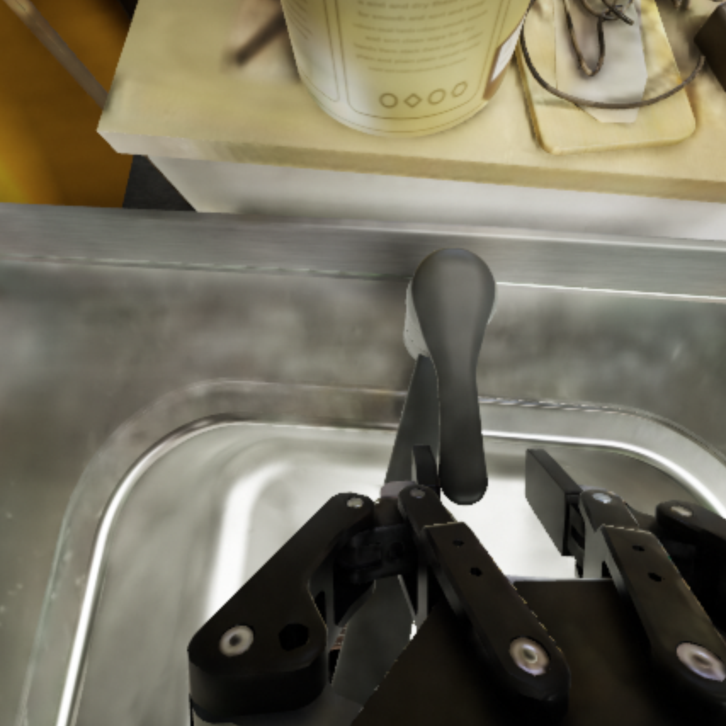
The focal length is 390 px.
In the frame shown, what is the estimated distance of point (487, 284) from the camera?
171mm

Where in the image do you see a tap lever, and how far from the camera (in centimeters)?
(446, 315), 16.7 centimeters

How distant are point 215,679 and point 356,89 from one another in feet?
1.01

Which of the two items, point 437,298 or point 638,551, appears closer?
point 638,551

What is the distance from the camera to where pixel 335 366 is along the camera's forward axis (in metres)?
0.28

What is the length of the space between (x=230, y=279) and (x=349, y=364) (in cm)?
11.2

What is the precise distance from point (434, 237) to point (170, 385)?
0.21 meters

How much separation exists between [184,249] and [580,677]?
0.954ft

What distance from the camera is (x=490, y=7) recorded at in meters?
0.21

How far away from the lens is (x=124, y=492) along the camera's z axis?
272mm

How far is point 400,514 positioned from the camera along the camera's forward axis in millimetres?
117

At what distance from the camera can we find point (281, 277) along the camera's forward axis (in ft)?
0.95

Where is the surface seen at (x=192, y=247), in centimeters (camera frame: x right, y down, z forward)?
(-11.6, -8.0, 26.7)

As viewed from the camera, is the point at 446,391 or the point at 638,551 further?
the point at 446,391

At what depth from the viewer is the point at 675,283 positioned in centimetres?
25.0

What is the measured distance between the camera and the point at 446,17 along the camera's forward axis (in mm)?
204

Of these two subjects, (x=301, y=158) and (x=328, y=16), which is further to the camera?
(x=301, y=158)

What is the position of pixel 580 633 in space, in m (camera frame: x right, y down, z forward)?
(0.040, 0.049, 0.073)
